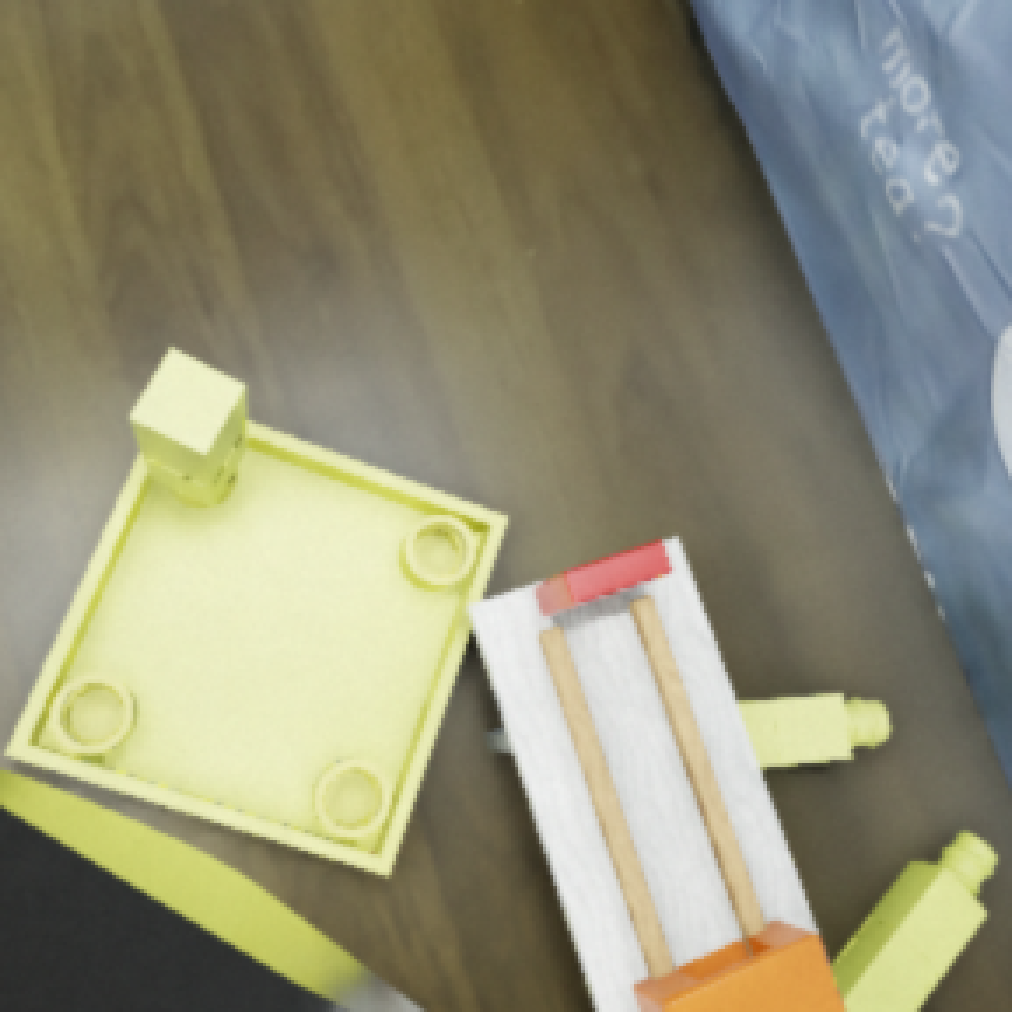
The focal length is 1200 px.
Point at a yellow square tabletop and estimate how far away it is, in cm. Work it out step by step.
Pixel: (341, 681)
Opposite edges: (196, 815), (319, 448)
Size in the image = √((319 - 196)² + (815 - 448)²) = 387 px
Real size ≈ 16.1 cm
Depth = focal length × real size / size in the image = 1200 × 16.1 / 387 = 49.9 cm
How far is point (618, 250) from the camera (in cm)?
63.5
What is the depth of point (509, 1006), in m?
0.53
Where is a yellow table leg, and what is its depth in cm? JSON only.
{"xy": [772, 733], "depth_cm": 56.1}
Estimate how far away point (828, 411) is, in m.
0.64
